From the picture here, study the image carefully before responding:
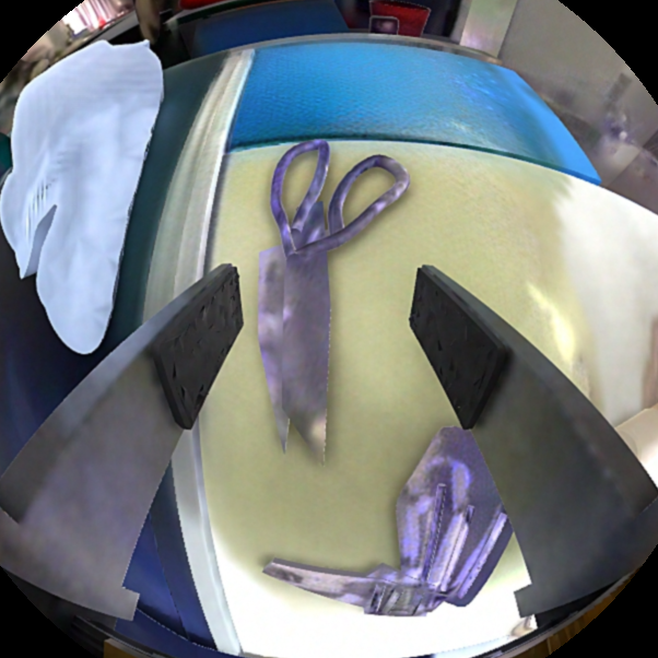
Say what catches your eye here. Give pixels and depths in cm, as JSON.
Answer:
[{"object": "pale fabric", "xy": [83, 181], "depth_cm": 16.7}, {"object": "purple scissors", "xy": [290, 345], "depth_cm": 14.2}]

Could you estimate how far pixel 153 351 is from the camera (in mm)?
43

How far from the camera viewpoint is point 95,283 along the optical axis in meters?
0.16

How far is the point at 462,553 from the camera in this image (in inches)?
4.48

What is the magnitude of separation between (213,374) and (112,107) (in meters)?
0.40

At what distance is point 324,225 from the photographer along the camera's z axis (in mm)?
159

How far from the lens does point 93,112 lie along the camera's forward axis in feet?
0.57

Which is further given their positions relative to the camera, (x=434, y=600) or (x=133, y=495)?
(x=434, y=600)

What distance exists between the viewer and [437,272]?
0.265ft

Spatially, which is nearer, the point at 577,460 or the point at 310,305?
the point at 577,460

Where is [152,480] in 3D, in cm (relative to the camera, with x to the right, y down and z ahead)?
(-3.2, 2.8, 3.8)

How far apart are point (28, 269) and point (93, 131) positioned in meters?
0.18

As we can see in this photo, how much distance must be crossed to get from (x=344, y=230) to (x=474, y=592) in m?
0.25

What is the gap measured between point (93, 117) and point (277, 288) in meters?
0.35

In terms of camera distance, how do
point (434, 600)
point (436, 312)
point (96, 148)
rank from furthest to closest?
point (96, 148)
point (434, 600)
point (436, 312)

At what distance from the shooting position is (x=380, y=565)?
0.381 ft

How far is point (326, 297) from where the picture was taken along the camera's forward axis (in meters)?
0.15

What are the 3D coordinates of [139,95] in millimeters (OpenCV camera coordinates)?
(-245, -304, 205)
